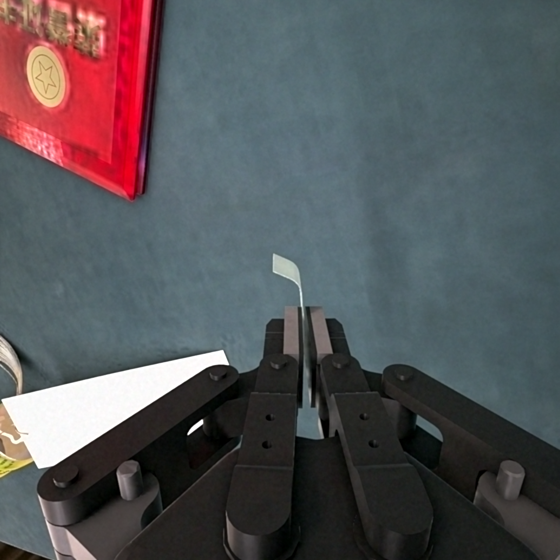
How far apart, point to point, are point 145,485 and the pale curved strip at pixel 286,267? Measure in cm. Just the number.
9.0

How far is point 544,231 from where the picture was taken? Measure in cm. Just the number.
20.1

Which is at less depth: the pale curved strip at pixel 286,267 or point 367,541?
point 367,541

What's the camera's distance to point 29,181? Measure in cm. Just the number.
34.1

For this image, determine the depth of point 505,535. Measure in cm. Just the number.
8.8

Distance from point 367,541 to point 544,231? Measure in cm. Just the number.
16.9

